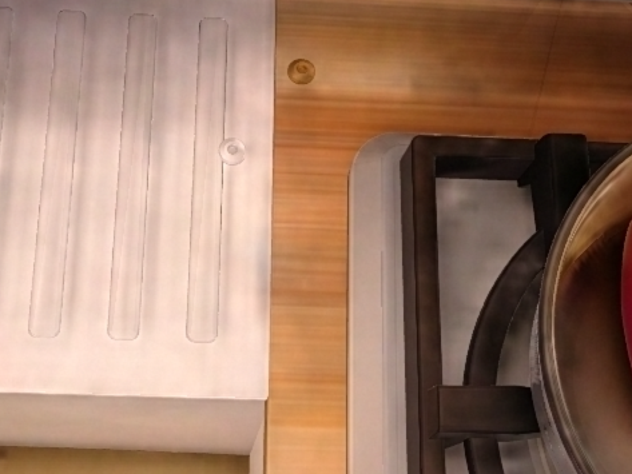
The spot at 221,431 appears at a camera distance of 29.3 cm.
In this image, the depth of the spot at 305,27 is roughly 27.4 cm.
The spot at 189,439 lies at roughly 30.9 cm from the camera.
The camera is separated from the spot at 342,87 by 26.9 cm.
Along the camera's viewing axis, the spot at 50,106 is 25.7 cm out.
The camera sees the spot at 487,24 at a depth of 28.0 cm.
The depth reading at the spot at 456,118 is 27.0 cm.
